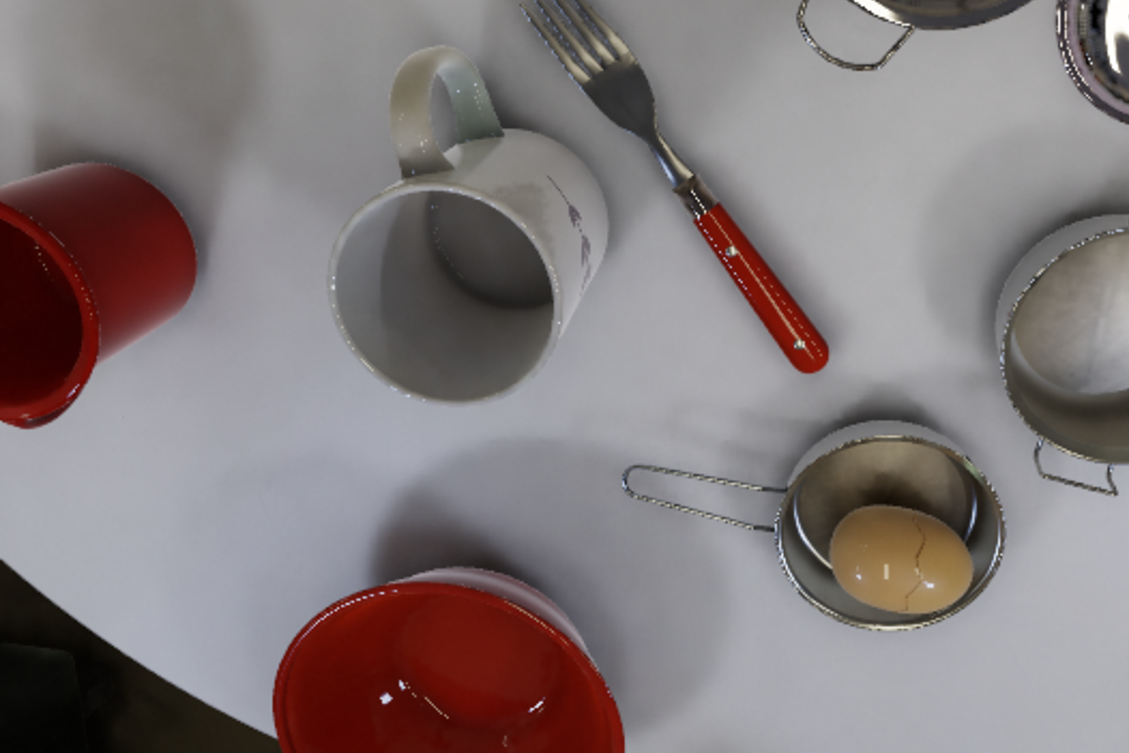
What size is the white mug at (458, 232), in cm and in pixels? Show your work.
True size ≈ 8.8 cm
Opposite edges: (369, 200), (592, 280)
Size in the image = √((592 − 369)² + (280 − 200)²) = 237 px
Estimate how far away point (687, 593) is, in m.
0.471
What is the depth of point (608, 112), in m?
0.398
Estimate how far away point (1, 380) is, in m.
0.389
